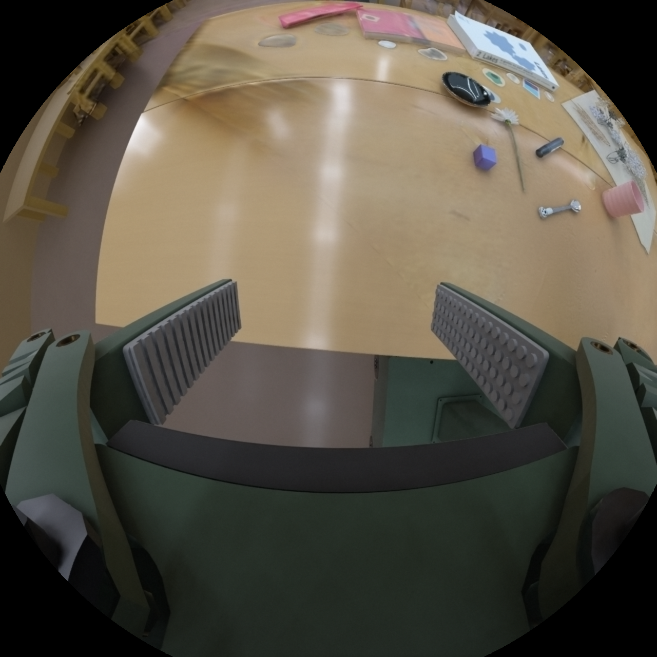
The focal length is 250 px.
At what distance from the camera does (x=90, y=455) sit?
1.3 centimetres

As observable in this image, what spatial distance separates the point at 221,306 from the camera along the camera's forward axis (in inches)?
3.45

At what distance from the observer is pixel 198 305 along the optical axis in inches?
2.77

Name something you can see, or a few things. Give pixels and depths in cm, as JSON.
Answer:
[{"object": "small black bowl", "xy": [460, 84], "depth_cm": 26.8}, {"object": "purple cube", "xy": [480, 155], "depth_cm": 27.3}, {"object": "white flower", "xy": [510, 116], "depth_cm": 25.4}]

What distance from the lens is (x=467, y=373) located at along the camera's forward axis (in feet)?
2.484

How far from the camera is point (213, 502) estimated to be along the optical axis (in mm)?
15

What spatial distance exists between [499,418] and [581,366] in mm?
769

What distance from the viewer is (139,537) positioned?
10 mm

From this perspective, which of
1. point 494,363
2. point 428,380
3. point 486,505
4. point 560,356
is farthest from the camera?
point 428,380

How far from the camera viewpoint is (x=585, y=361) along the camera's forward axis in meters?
0.026

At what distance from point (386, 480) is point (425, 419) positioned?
87.8cm

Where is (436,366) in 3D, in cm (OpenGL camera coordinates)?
(35.0, -12.3, -75.8)

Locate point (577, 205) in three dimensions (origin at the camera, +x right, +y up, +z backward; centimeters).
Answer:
(50.8, 25.2, -28.3)

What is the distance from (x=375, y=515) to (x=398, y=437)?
88.4cm

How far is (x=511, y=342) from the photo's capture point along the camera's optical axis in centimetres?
5.1

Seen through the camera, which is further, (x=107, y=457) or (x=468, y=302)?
(x=468, y=302)

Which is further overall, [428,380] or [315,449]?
[428,380]
